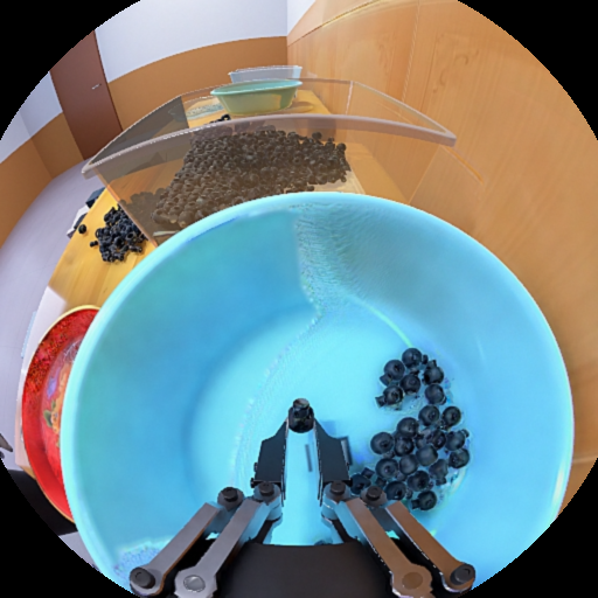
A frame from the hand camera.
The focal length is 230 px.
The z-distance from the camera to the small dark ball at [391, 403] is 15 cm.
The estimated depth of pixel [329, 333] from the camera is 19 cm.
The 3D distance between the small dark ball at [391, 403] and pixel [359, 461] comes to 5 cm.
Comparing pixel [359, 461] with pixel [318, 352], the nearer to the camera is pixel [359, 461].
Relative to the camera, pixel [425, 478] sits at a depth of 12 cm.
